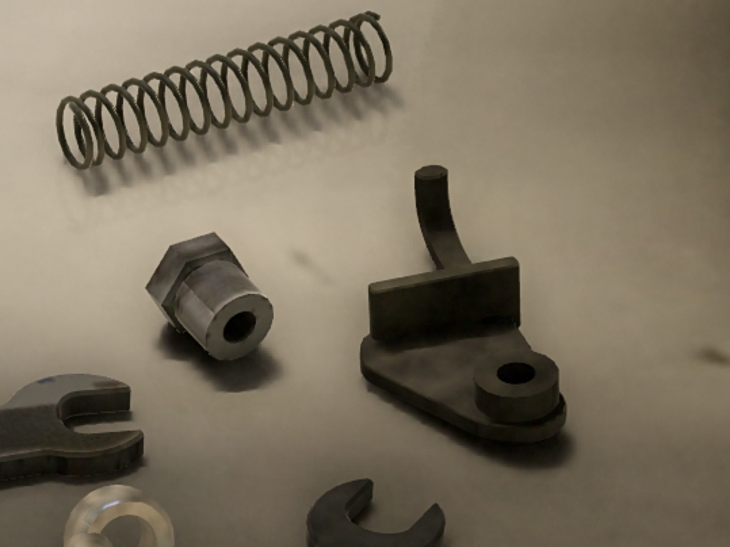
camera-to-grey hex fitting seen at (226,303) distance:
74.7 centimeters
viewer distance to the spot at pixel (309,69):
81.2 centimeters
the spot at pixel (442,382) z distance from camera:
74.5 centimeters
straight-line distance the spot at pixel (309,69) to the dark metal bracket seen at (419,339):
7.4 centimeters
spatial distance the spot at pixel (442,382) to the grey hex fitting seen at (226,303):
3.5 centimeters
